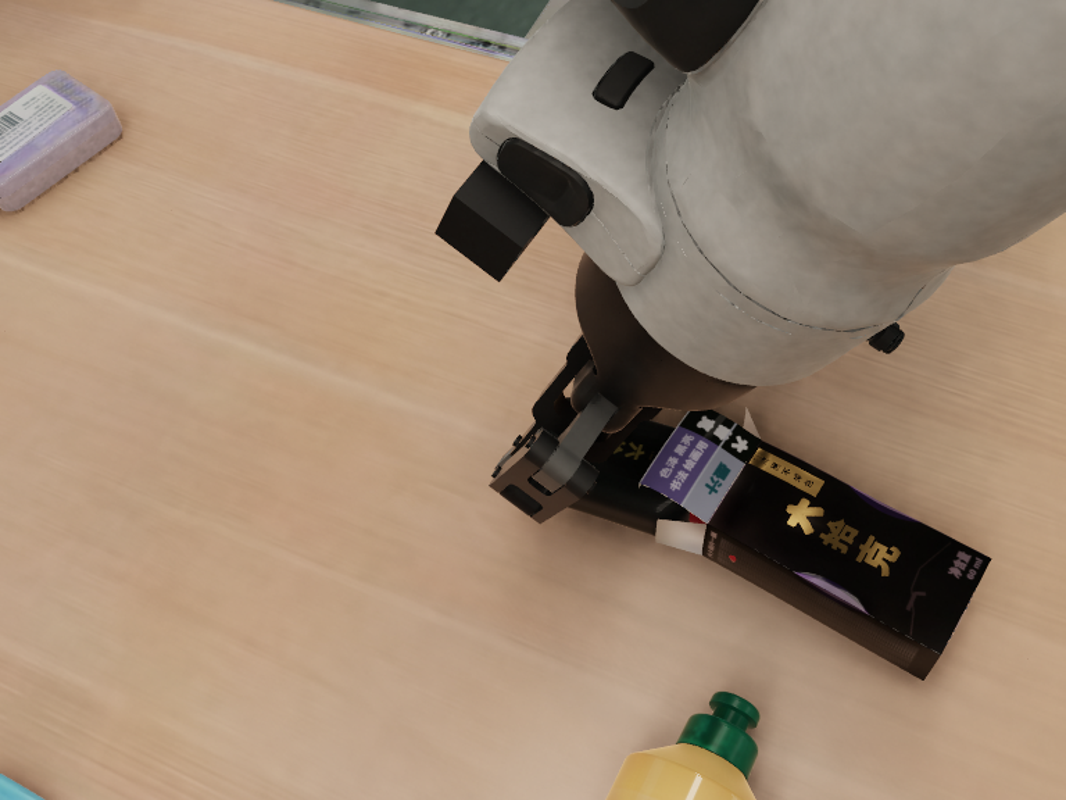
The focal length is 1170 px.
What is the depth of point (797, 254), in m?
0.281
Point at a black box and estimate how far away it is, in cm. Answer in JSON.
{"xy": [783, 549], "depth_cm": 49.3}
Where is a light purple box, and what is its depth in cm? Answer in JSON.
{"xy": [50, 135], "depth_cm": 67.2}
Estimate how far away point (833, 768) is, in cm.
47.5
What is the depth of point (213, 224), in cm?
65.8
